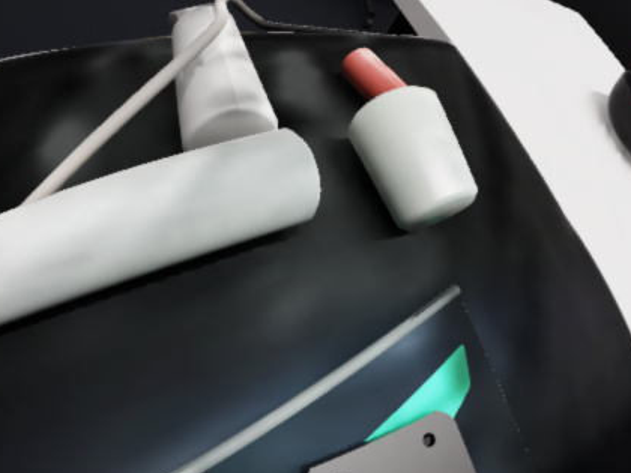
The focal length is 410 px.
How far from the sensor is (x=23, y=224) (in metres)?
0.11

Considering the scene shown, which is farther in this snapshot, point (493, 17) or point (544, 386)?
point (493, 17)

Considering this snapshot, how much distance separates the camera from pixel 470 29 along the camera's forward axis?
1.410ft

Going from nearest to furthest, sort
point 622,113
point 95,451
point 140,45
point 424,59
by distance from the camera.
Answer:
point 95,451, point 140,45, point 424,59, point 622,113

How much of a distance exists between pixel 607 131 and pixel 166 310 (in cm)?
58.3

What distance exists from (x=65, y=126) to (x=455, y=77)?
266 mm

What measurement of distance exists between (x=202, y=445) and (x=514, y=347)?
0.16 metres

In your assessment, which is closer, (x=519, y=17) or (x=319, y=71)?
(x=319, y=71)

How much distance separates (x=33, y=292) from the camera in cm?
10.9

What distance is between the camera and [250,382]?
147mm

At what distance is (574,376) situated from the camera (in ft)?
0.63

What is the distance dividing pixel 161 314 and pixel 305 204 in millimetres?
70

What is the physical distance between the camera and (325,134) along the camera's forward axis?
0.21 metres

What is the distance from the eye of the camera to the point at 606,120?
0.47 metres

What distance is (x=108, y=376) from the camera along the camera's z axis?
132 millimetres

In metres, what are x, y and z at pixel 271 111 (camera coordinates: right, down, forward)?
(-0.019, -0.051, 0.161)

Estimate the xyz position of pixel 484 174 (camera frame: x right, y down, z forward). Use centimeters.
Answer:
(10.8, -4.0, 24.2)
